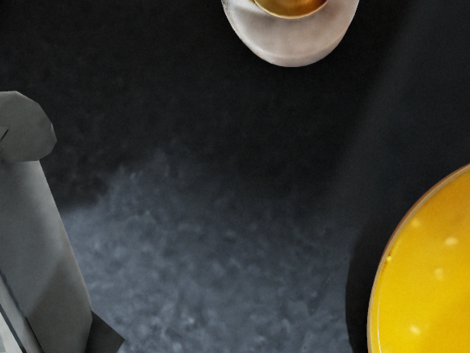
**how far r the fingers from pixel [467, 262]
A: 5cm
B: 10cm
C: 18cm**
B

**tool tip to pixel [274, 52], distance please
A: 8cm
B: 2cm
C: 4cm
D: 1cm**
C

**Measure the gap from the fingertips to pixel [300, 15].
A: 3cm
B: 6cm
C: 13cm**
A

